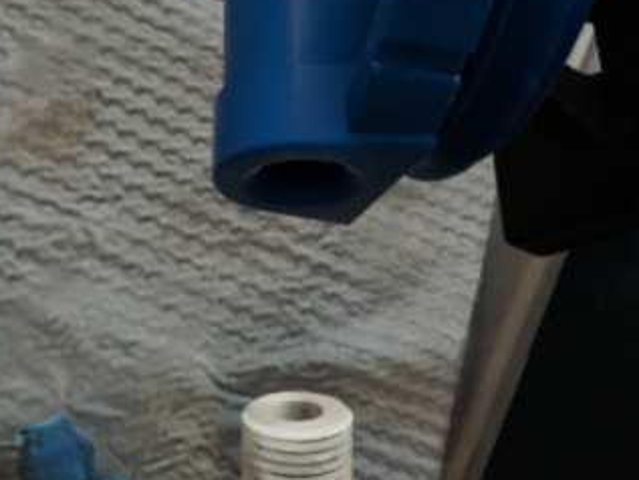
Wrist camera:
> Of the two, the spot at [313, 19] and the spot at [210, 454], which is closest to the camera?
Closer: the spot at [313, 19]
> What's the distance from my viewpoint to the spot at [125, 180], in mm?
It's 274 millimeters away.
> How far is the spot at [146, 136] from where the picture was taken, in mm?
I'd estimate 280 millimeters.
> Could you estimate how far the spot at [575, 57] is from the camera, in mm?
The depth is 394 millimeters.
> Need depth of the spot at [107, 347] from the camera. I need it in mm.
The depth is 261 millimeters.
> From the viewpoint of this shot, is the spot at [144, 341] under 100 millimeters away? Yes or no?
No.
